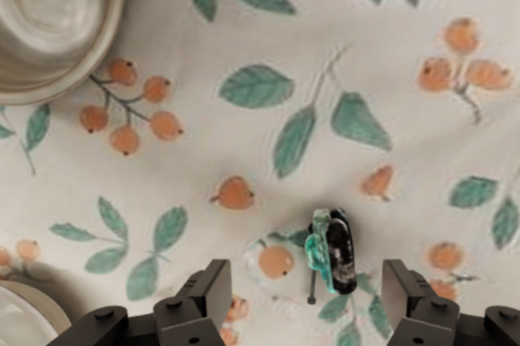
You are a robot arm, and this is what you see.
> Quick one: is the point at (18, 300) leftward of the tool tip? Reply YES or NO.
YES
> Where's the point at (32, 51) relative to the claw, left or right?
left
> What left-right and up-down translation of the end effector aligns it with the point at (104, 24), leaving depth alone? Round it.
10 cm left / 12 cm up
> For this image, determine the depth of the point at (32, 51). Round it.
22 cm
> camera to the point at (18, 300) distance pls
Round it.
21 cm
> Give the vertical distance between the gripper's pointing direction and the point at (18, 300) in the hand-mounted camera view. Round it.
4 cm down
